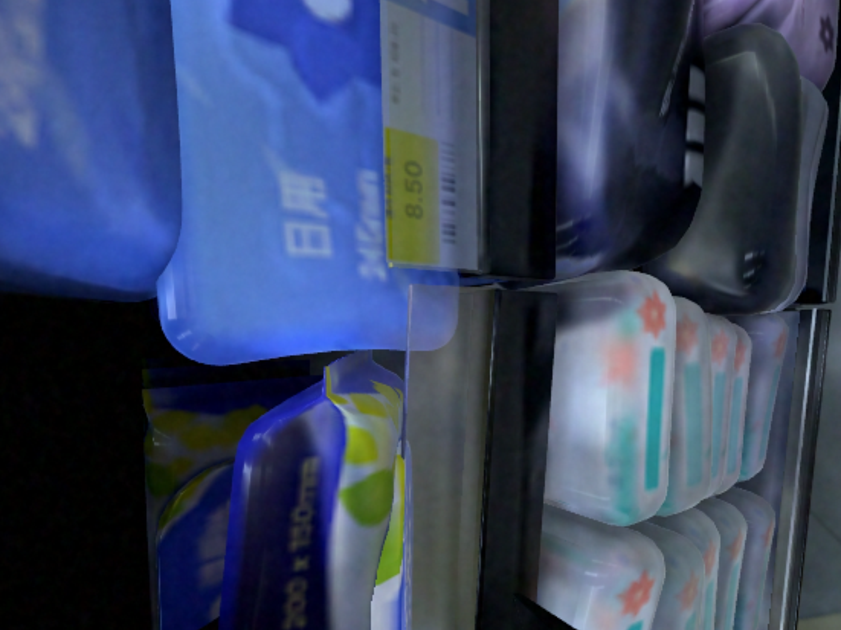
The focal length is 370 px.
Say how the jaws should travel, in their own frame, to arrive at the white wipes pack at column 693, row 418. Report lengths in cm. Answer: The arm brings its fingertips to the white wipes pack at column 693, row 418 by translating the gripper 15.9 cm right, 5.5 cm up and 6.1 cm forward.
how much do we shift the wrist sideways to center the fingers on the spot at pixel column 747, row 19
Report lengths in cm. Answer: Compared with the fingertips, the spot at pixel column 747, row 19 sits off to the side by 19.2 cm right.
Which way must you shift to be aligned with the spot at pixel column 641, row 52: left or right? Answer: The side of the gripper that the spot at pixel column 641, row 52 is on is the right.
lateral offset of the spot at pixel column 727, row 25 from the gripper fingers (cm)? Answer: The left/right gap between the gripper fingers and the spot at pixel column 727, row 25 measures 18.4 cm right.
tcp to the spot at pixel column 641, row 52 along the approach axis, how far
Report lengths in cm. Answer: The forward distance from the fingertips along the gripper's pointing direction to the spot at pixel column 641, row 52 is 4.0 cm.
